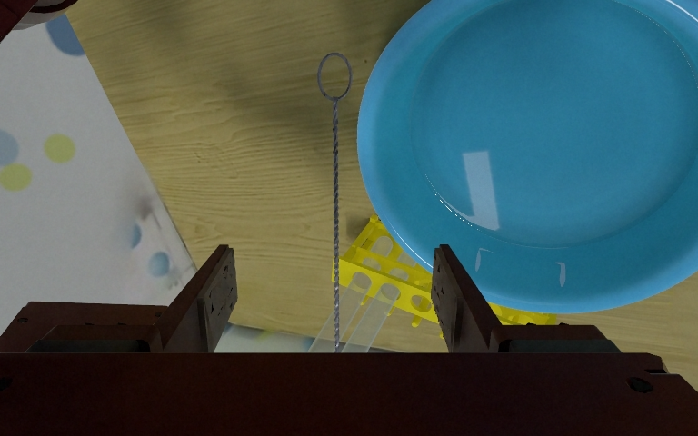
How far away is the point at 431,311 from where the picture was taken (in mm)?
452

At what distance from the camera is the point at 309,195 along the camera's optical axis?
1.828ft

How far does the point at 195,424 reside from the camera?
0.258 ft

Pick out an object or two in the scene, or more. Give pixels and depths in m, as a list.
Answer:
- tube brush (334,138): 0.177 m
- clear test tube (347,300): 0.432 m

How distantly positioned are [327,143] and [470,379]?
43.3cm

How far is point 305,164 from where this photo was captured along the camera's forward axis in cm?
53.5

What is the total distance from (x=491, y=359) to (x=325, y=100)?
0.414 meters

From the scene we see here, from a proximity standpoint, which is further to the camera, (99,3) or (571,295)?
(99,3)

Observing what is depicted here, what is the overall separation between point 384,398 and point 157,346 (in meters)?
0.059

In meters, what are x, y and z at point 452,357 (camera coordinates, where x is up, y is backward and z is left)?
(-0.029, -0.096, -0.021)

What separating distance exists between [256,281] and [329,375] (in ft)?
2.039

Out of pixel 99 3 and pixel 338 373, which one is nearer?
pixel 338 373

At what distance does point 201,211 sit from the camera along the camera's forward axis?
66.4cm

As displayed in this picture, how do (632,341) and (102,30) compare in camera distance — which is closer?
(632,341)

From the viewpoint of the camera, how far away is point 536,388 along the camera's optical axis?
0.286 ft

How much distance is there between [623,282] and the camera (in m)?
0.356

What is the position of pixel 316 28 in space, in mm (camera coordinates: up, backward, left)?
(180, -441, 31)

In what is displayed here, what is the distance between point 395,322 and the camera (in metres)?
0.608
